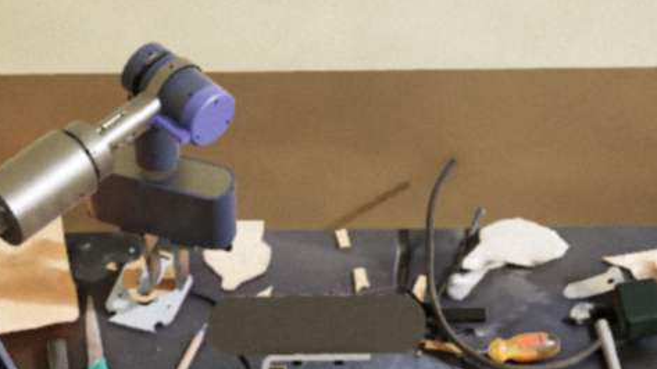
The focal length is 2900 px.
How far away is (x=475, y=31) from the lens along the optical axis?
3.044 m

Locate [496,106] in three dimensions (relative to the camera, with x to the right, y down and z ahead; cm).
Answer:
(18.2, -8.5, 312.9)

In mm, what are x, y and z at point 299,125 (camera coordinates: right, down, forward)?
(-32, -64, 3152)

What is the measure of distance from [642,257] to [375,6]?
401 mm

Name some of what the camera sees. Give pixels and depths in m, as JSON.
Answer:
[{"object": "white crumpled wad", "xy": [532, 243], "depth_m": 3.111}, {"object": "dark block", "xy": [649, 311], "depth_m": 3.024}, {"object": "thick curved hose", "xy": [572, 361], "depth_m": 3.012}]

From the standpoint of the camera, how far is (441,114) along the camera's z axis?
313.9cm

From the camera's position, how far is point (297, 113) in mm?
3137

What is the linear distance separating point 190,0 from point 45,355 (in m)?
0.404

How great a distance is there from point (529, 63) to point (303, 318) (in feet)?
3.486

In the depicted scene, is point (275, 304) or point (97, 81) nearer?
point (275, 304)

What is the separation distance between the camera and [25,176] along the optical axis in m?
2.690

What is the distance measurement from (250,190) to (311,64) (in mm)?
214

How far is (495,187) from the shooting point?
322.8 centimetres

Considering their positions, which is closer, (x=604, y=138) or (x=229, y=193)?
(x=229, y=193)

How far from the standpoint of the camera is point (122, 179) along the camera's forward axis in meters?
2.924

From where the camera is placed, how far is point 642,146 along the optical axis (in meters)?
3.177

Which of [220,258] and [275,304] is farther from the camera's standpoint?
[220,258]

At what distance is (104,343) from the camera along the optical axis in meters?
3.049
